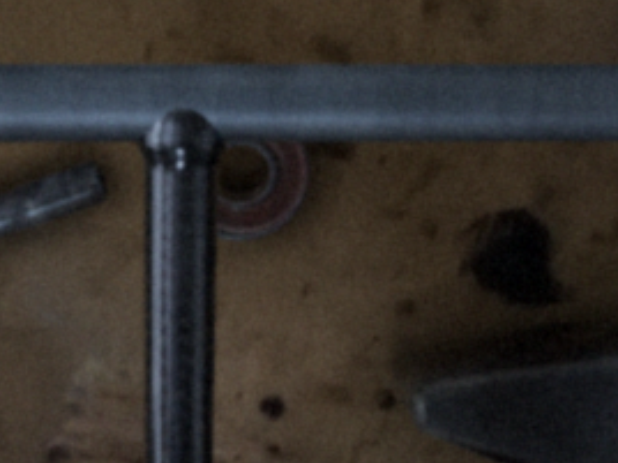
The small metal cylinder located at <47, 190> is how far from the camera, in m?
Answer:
0.283
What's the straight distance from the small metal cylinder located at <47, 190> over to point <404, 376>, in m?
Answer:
0.119
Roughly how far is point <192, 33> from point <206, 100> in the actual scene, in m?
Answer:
0.204
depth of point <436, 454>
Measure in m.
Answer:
0.333
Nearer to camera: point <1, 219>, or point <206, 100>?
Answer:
point <206, 100>
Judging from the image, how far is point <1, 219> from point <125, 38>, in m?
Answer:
0.064
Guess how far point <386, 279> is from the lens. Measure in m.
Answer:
0.315
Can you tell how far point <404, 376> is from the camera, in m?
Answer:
0.304
